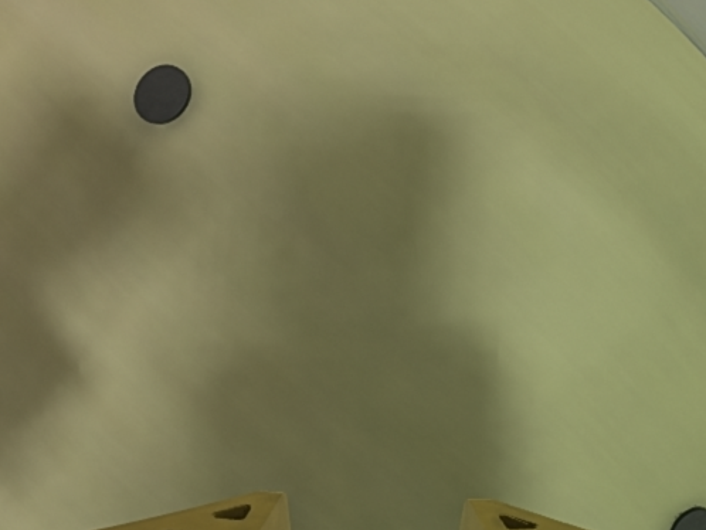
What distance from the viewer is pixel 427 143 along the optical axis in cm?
14.9

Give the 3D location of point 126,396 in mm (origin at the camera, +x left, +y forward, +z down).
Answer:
(75, 161, 41)

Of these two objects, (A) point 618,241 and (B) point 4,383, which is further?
(B) point 4,383

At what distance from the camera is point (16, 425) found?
167 millimetres

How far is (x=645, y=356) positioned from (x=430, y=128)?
95mm

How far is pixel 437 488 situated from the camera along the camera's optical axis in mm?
153

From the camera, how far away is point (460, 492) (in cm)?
15.2

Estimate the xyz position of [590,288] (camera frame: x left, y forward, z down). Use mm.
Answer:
(-70, 146, 6)

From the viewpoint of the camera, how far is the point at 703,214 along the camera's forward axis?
5.55 inches

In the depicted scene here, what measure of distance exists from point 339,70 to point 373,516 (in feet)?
0.452

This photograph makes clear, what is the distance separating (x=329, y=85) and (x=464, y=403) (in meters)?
0.102

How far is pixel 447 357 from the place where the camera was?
151 mm

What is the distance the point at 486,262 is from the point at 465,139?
0.036 metres

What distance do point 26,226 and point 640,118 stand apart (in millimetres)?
203

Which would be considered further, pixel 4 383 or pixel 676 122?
pixel 4 383

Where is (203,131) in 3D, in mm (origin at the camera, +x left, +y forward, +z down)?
(45, 155, -41)

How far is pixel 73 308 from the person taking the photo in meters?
0.161

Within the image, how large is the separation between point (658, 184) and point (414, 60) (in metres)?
0.082

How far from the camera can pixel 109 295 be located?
0.524 ft

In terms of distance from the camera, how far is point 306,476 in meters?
0.156

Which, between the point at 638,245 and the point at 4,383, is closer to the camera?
the point at 638,245
